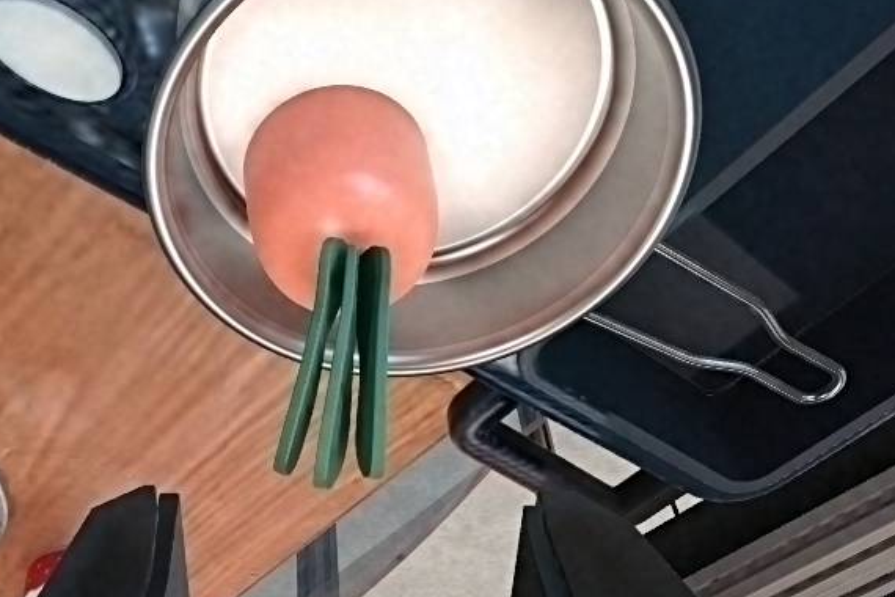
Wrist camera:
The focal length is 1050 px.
Would you say the spot at pixel column 489, row 43 is less than 7 centimeters from the gripper's fingertips?
no
Euclidean distance, fingertips → the white stove button, in cm?
roughly 12.4 centimeters
What is the depth value of the carrot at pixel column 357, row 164, in cm?
roughly 18.6 centimeters
